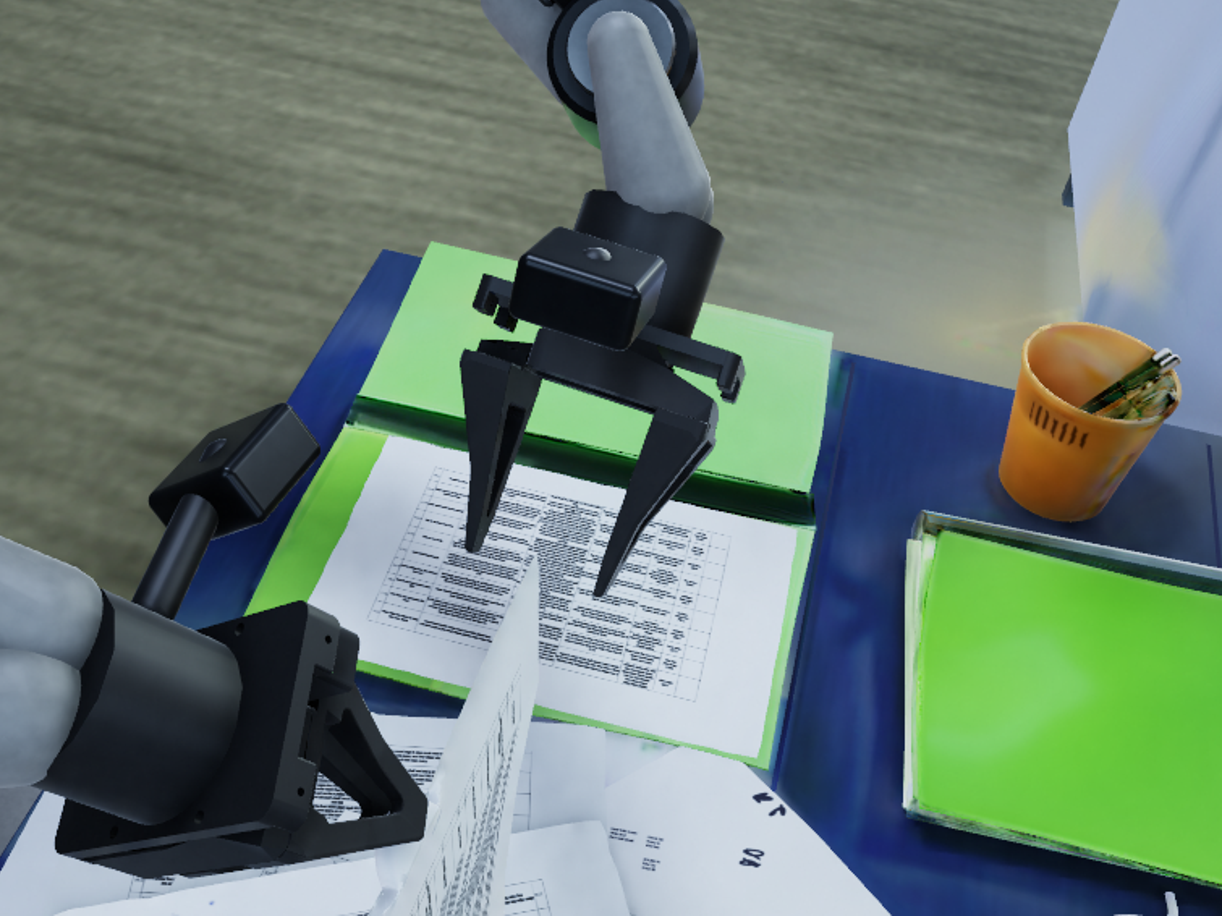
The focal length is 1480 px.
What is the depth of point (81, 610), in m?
0.406
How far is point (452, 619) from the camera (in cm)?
104.0
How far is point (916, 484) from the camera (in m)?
1.184
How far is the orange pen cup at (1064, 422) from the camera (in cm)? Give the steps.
Physical size ≈ 15.4 cm
Opposite edges: (1011, 496), (1129, 335)
Size in the image = √((1129 − 1011)² + (496 − 335)²) = 200 px
Depth = focal length × physical size / size in the image = 1480 × 15.4 / 200 = 114.0 cm
